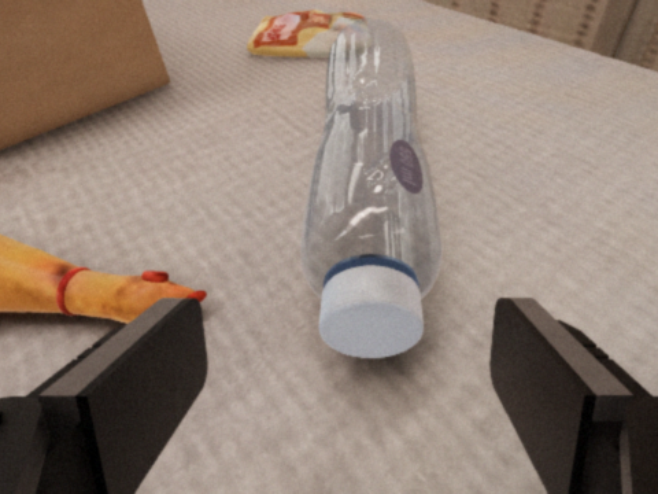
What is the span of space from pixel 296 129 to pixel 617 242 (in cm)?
21.3

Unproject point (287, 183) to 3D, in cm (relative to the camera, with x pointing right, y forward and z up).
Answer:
(-2.5, 25.2, 3.9)

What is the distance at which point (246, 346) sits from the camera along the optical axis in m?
0.176

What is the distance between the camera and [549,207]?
8.69 inches

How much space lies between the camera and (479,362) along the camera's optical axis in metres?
0.161

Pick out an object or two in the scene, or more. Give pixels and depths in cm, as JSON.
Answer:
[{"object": "clear plastic bottle", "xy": [369, 61], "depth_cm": 22.9}]

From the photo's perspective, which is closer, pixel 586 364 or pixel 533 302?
pixel 586 364

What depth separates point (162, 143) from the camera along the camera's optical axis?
29.3 centimetres

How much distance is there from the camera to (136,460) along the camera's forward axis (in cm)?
6.9

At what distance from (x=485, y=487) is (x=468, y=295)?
0.259 ft

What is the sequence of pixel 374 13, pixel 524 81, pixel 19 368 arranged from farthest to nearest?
1. pixel 374 13
2. pixel 524 81
3. pixel 19 368

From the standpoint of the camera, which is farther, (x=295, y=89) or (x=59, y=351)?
(x=295, y=89)

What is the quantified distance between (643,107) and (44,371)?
401 millimetres

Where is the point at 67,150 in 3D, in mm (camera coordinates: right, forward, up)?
(-175, 294, 65)

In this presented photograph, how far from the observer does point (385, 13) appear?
46.4 cm

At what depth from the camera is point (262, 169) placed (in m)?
0.264

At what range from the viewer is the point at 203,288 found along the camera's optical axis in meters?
0.199

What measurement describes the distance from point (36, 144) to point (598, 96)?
1.363 ft
